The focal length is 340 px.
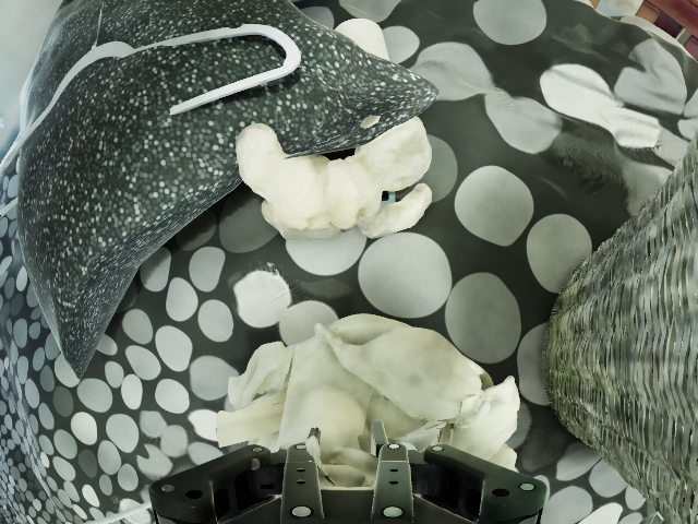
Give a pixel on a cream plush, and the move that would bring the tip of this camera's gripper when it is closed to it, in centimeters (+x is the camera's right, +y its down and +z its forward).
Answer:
(357, 189), offset (0.6, -15.3, 7.1)

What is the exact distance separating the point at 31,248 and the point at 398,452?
1.182 feet

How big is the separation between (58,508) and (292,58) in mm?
658

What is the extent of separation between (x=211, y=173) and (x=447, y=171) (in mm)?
212

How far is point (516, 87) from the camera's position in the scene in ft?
1.03

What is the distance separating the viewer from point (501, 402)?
0.523 ft

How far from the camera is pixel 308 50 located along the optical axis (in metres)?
0.25

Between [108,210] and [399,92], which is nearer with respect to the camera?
[108,210]

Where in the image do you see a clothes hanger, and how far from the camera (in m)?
[92, 56], 0.237 m

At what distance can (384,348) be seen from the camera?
0.17 metres

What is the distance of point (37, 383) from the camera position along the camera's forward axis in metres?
0.30

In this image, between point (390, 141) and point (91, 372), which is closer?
point (390, 141)

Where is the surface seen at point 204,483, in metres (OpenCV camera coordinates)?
(-0.049, 0.075, 0.090)

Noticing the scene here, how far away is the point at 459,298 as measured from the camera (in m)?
0.27

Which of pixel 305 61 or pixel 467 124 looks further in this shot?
pixel 467 124

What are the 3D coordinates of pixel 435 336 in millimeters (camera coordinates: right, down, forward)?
(50, 43, 185)

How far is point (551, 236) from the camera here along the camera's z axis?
284mm

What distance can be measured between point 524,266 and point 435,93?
17.5 centimetres

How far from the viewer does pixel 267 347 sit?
0.22m
